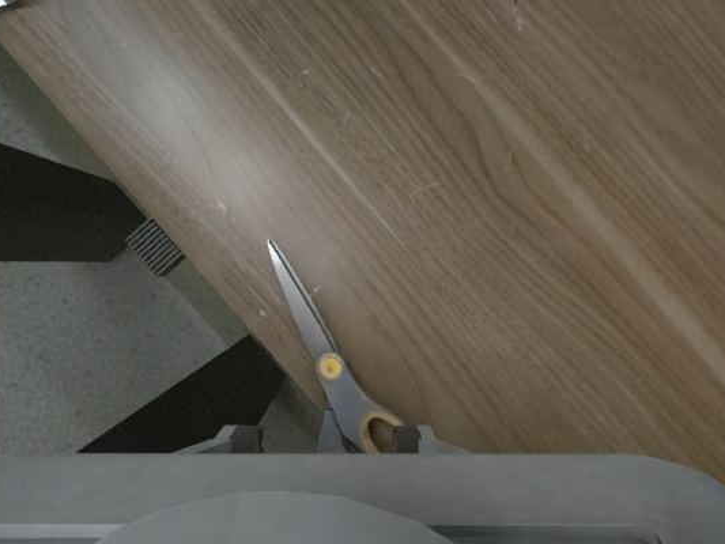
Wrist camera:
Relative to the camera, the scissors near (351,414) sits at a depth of 31.3cm.
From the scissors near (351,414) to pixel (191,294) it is 96.6cm.
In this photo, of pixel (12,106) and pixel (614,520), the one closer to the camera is pixel (614,520).
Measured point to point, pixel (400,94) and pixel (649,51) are 16.9cm apart.
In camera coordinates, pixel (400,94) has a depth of 32.1cm.
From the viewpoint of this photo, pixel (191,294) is 118.3cm away.
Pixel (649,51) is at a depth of 32.4cm.
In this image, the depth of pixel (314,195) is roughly 32.1cm.
